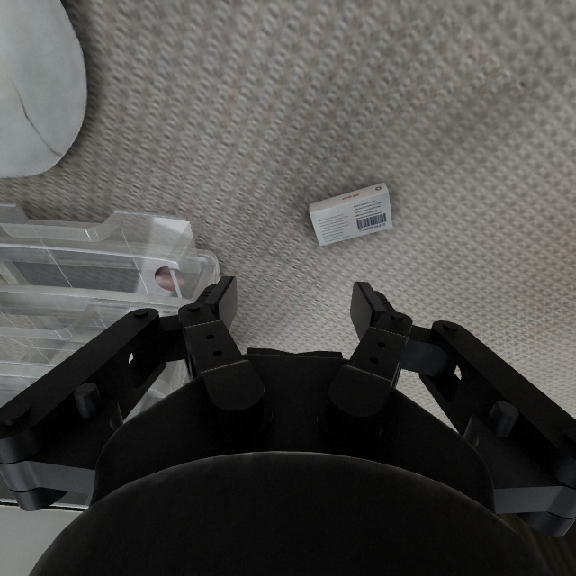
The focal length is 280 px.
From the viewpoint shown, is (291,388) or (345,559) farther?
(291,388)

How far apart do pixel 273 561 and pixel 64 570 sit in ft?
0.068

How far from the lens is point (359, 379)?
6.7 cm

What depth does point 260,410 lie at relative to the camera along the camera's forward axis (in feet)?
0.203

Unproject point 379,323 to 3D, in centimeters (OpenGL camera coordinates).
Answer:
(3.5, -1.4, -10.7)

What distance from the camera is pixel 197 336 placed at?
0.086 metres

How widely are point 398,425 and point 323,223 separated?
0.164 meters

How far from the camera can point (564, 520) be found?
63mm

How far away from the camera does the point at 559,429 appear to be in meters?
0.065

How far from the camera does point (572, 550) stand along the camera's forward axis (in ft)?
2.383

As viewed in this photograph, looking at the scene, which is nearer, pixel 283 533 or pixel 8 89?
pixel 283 533

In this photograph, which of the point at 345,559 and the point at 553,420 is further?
the point at 553,420

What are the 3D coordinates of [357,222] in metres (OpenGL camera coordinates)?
(0.051, 0.048, -0.207)

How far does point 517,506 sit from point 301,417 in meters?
0.051

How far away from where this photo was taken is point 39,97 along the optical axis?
0.563 ft

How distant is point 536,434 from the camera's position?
0.065 meters

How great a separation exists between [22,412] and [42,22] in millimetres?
198

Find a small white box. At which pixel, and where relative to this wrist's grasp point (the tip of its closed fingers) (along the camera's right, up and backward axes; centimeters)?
[355, 217], offset (4.6, 5.5, -4.7)
